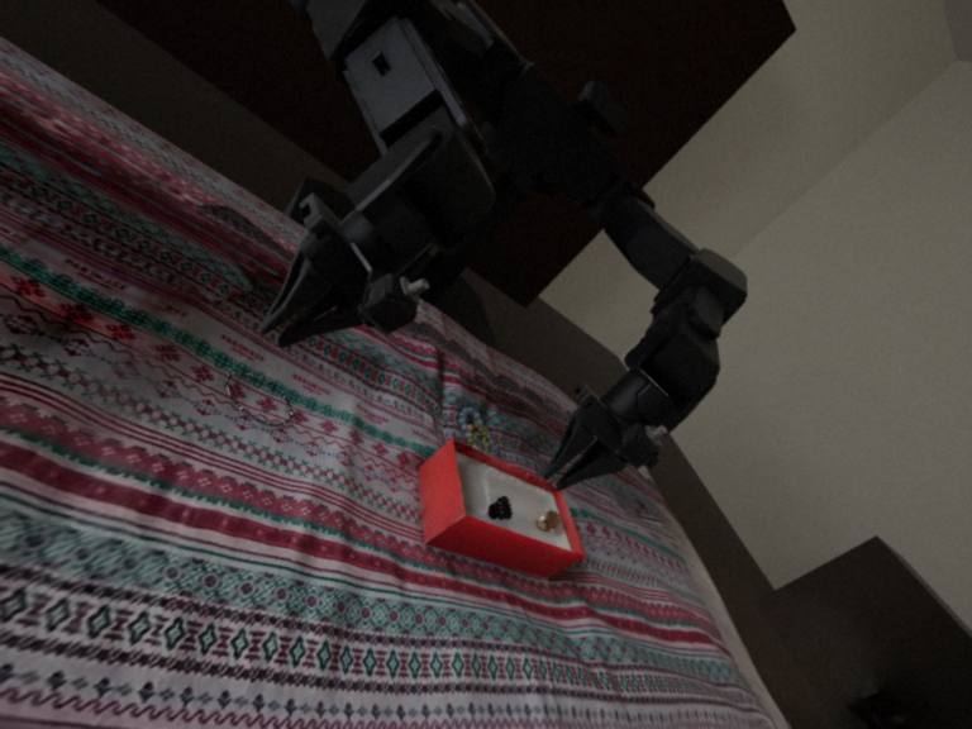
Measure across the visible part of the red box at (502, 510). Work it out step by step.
Real size: about 10.9 cm
Edges: (488, 561), (515, 467)
Size in the image = sqrt((515 - 488)^2 + (561 - 467)^2) = 98 px
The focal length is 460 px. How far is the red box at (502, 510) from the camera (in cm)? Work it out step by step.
Distance = focal length * real size / size in the image = 460 * 10.9 / 98 = 51.2 cm
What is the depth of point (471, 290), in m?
1.482
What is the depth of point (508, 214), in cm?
105.4
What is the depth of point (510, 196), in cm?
103.0
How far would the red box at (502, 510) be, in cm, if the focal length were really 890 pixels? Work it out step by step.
Distance = focal length * real size / size in the image = 890 * 10.9 / 98 = 99.0 cm
